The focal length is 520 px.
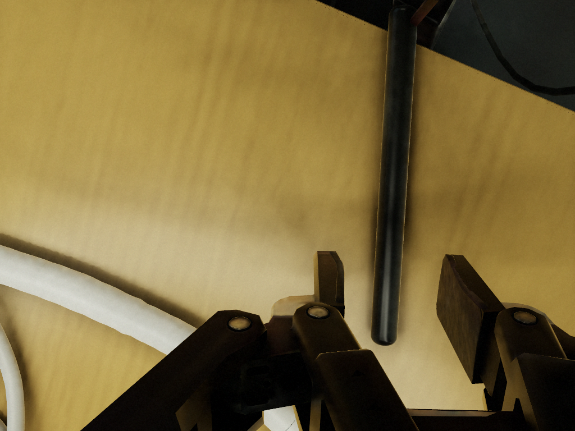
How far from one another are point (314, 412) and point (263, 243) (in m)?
0.102

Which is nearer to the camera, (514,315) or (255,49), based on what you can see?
(514,315)

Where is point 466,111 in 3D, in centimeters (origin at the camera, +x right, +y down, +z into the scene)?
(6.6, -3.8, 19.2)

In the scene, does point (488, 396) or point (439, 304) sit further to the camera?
point (439, 304)

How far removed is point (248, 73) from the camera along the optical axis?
19.2 centimetres

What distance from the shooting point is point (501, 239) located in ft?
0.650

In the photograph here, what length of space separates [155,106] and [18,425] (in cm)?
13.4

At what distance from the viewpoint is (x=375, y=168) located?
19.6cm

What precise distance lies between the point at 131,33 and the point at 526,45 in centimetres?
114.0

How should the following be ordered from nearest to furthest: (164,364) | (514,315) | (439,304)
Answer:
(164,364) → (514,315) → (439,304)

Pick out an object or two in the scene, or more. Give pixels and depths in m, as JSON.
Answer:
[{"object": "thin black rod", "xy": [389, 212], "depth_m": 0.188}, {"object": "curved thick white rope", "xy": [159, 333], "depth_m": 0.192}]

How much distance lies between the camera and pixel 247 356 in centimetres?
11.2

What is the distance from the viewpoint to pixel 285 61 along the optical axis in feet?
0.628

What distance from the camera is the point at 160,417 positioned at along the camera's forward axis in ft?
0.291

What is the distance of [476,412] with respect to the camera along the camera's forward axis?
9.7 centimetres

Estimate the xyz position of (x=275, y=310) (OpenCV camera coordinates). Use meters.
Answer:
(-0.003, 0.024, 0.135)

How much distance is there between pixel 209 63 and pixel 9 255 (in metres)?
0.102

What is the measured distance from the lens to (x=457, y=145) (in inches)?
7.63
